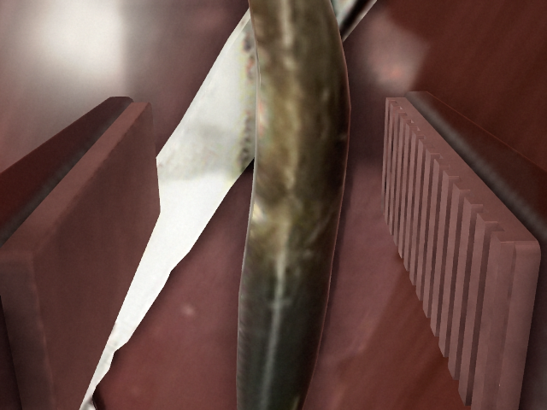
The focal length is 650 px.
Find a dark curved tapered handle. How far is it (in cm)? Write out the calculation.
Pixel: (314, 176)
Edges: (250, 203), (340, 206)
Size in pixels = √((340 - 250)² + (206 - 203)²) = 90 px
Real size ≈ 1.6 cm
Distance from the camera = focal length · real size / size in pixels = 650 · 1.6 / 90 = 11.6 cm
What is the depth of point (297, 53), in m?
0.101
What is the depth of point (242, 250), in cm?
13.4
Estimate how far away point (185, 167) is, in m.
0.124
